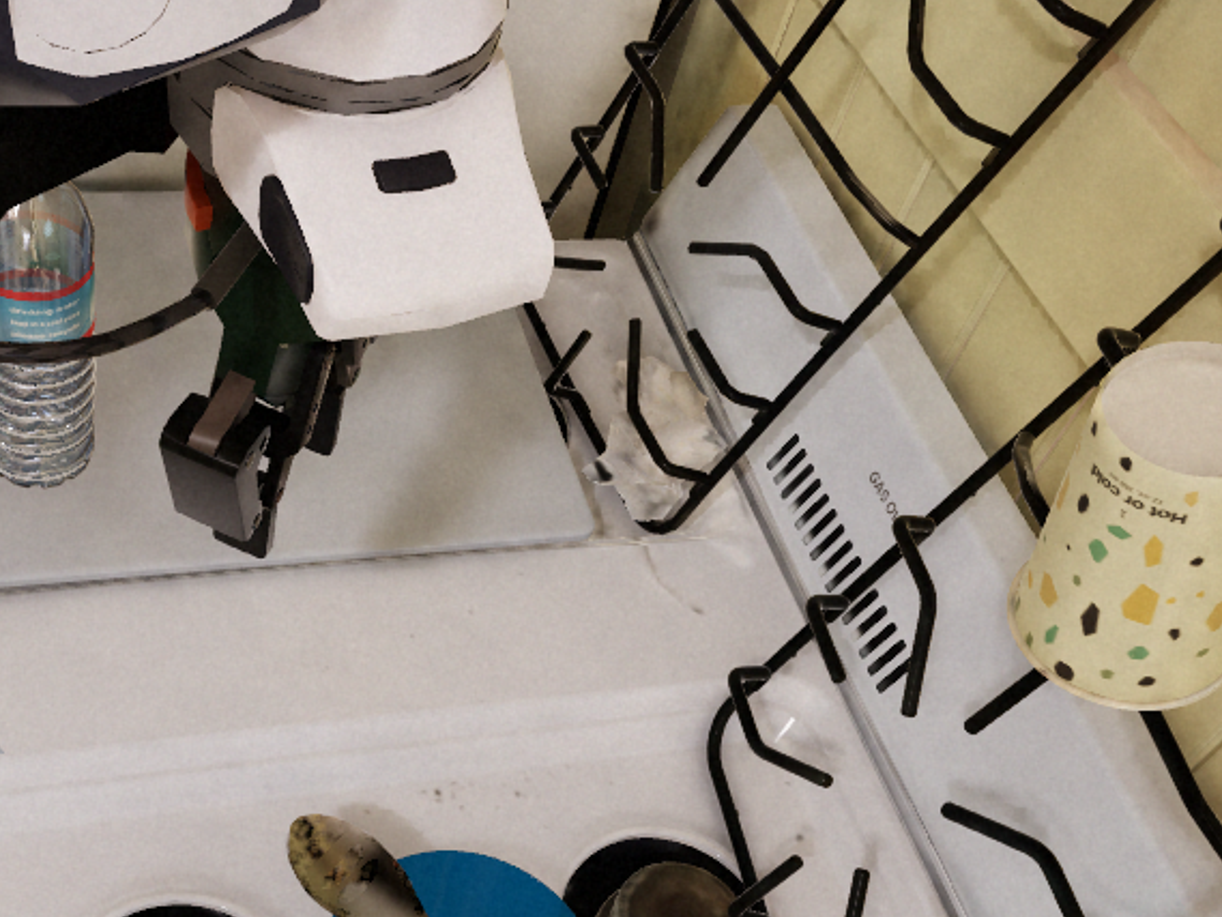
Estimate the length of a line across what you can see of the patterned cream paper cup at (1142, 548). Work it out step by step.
Actual size ~ 12.9 cm
Edge pixels: (1106, 706), (1190, 341)
Size in pixels = sqrt((1190 - 1106)**2 + (706 - 341)**2) = 375 px
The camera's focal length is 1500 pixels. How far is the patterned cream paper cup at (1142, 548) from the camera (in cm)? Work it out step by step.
Depth = focal length * actual size / size in pixels = 1500 * 12.9 / 375 = 51.6 cm
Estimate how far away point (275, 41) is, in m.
0.357
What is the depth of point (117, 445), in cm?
78.1
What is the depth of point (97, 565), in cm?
73.2
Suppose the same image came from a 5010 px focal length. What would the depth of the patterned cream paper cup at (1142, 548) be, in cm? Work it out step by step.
Depth = focal length * actual size / size in pixels = 5010 * 12.9 / 375 = 172.3 cm
